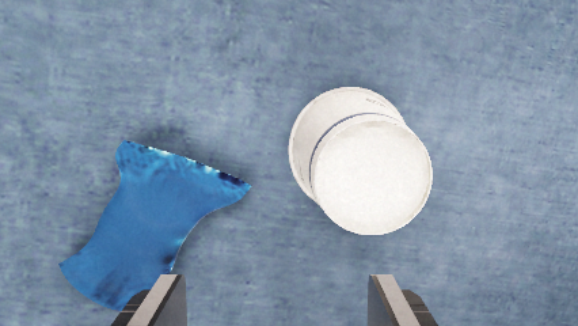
### What's the distance from my viewpoint to the blue wrapped snack packet at <158, 203>?
A) 0.49 metres B) 0.29 metres
B

### Not the pixel distance, the real one: how far is the white paper cup at <329, 135> from point <276, 281>?
A) 0.22 metres B) 0.38 metres C) 0.13 metres
C

### what is distance of point <223, 146> to the camera
A) 0.21 metres B) 0.31 metres
B

